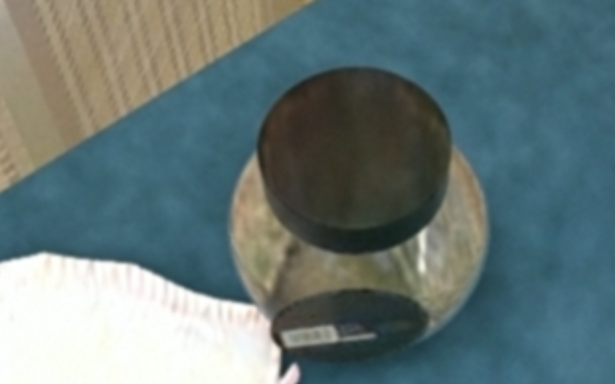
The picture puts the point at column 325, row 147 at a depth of 15.4 inches.
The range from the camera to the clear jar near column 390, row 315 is 16.2 inches.
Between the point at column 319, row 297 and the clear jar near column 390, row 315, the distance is 1.3 inches.
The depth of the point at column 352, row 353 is 17.1 inches.
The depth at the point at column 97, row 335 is 17.3 inches.
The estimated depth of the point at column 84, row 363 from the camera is 17.0 inches.
